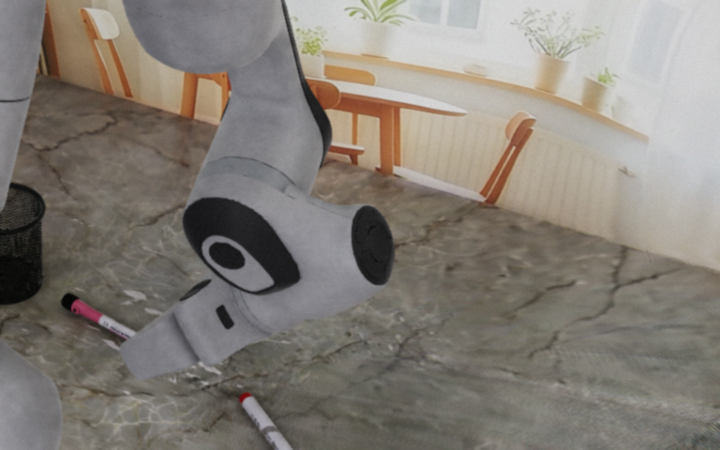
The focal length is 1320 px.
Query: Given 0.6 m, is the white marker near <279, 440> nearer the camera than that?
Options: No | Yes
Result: No
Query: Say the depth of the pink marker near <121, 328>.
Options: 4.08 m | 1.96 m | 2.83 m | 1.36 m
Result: 1.36 m
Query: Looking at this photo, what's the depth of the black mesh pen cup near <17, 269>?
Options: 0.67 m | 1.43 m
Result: 1.43 m
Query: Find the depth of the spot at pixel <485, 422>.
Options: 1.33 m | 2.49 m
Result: 1.33 m
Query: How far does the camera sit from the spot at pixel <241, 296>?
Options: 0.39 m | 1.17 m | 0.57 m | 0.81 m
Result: 1.17 m
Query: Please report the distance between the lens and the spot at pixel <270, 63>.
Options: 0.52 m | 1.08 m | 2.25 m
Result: 1.08 m
